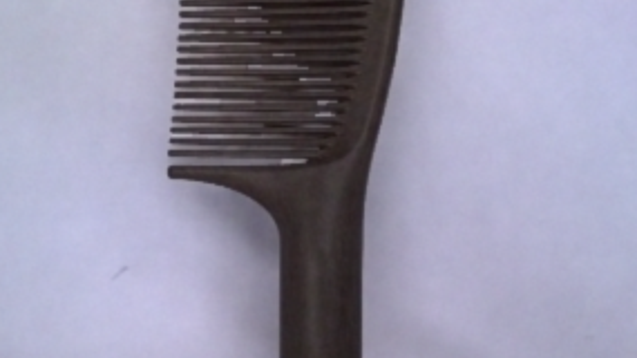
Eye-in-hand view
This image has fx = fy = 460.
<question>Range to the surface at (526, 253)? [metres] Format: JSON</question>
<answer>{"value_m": 0.144}</answer>
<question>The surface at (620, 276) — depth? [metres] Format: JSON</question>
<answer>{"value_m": 0.146}</answer>
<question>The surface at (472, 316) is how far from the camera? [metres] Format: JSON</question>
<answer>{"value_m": 0.145}</answer>
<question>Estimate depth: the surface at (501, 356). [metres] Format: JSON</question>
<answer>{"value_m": 0.146}</answer>
